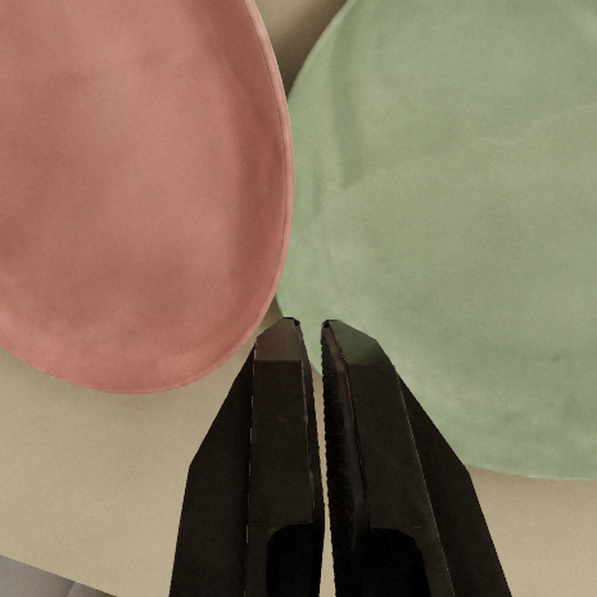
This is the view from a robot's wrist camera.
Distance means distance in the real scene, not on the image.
The straight-line distance between the spot at pixel <381, 184> and the spot at pixel <60, 412> is 217mm.
The straight-line distance between the spot at pixel <509, 310> and the spot at pixel <580, 488> is 102mm.
The straight-line distance between the spot at pixel <507, 548> and the spot at pixel <118, 456> is 207mm.
Between the spot at pixel <509, 310> and the spot at pixel <325, 574>, the one that lies farther from the camera is the spot at pixel <325, 574>.
Relative to the camera, the spot at pixel <118, 456> sits at a depth of 310mm.
